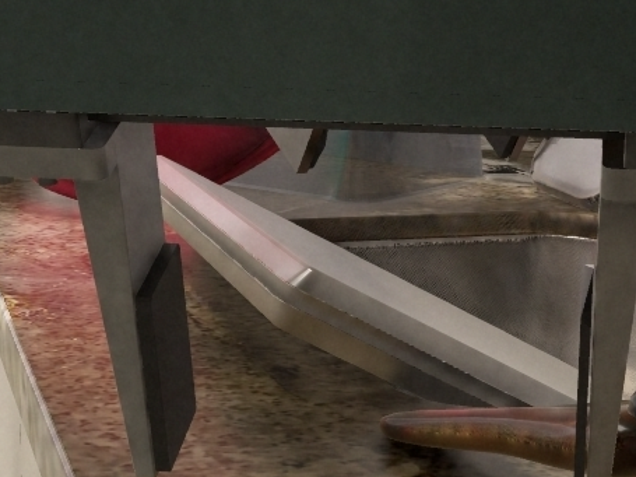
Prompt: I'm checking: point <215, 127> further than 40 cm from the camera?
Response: Yes.

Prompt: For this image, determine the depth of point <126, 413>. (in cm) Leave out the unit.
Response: 31.2

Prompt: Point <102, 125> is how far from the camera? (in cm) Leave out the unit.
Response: 28.6

